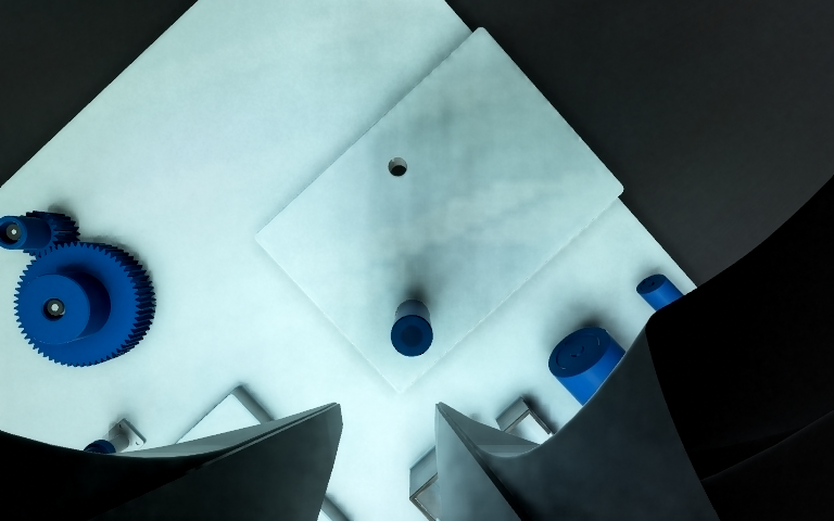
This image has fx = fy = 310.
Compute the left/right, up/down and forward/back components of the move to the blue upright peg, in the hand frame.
0.7 centimeters right; 2.0 centimeters up; 1.8 centimeters forward
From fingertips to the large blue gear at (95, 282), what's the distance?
15.9 centimeters
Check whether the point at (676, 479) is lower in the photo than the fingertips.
Yes
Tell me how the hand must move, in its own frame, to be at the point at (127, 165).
14.1 centimeters left; 7.2 centimeters up; 9.1 centimeters forward
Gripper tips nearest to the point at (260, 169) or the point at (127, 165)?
The point at (260, 169)
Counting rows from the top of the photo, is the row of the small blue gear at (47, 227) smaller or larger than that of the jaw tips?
Smaller
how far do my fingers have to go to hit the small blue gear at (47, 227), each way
17.0 centimeters left; 4.6 centimeters up; 6.8 centimeters forward
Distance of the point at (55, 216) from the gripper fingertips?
19.3 centimeters
